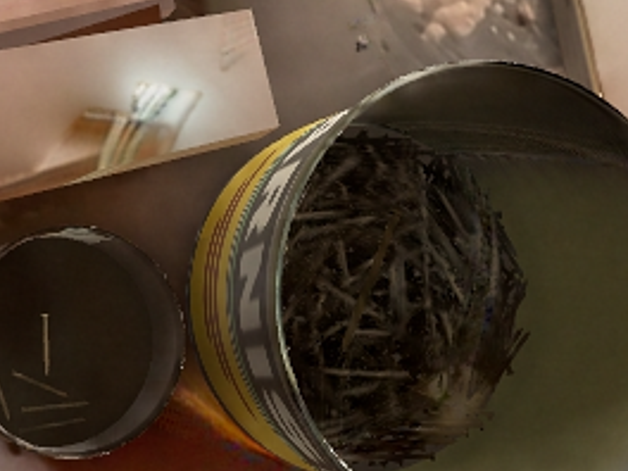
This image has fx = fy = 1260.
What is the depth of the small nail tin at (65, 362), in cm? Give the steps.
Physical size ≈ 10.4 cm
Endpoints: (65, 226), (65, 459)
Size in pixels = 459 - 226 = 233 px
Depth = focal length * physical size / size in pixels = 1260 * 10.4 / 233 = 56.2 cm
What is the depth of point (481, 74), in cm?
43.4
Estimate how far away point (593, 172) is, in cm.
47.9
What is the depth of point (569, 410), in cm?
50.0
